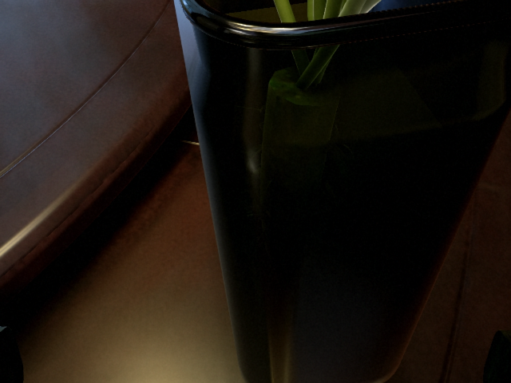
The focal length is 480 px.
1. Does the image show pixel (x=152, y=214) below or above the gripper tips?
Pixel (x=152, y=214) appears above the gripper tips in the image.
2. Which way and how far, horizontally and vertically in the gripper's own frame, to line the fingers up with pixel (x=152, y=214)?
Aligning the claw with pixel (x=152, y=214) in the end effector's frame takes 6.0 centimeters left and 6.7 centimeters down.
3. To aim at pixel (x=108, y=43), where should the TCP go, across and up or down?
Shift it 10.0 centimeters left and 1.7 centimeters up.
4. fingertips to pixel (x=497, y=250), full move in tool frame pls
Shift 13.2 centimeters right, 7.0 centimeters down and 14.3 centimeters forward.
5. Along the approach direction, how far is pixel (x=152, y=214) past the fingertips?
Around 17.7 centimeters forward.
